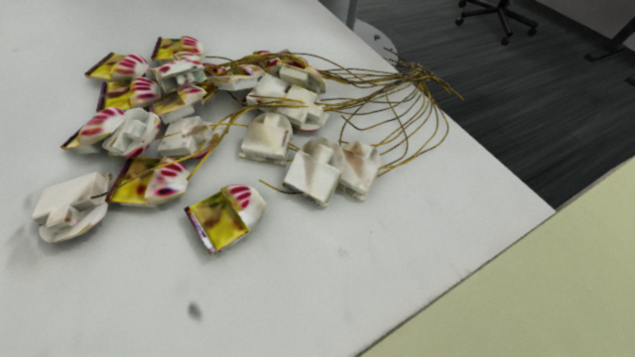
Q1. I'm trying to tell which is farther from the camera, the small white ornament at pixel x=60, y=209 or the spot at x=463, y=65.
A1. The spot at x=463, y=65.

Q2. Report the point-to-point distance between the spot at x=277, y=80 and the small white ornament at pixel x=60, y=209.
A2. 6.5 in.

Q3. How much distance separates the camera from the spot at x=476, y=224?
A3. 7.4 in.

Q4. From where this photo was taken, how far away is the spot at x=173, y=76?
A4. 7.8 in.

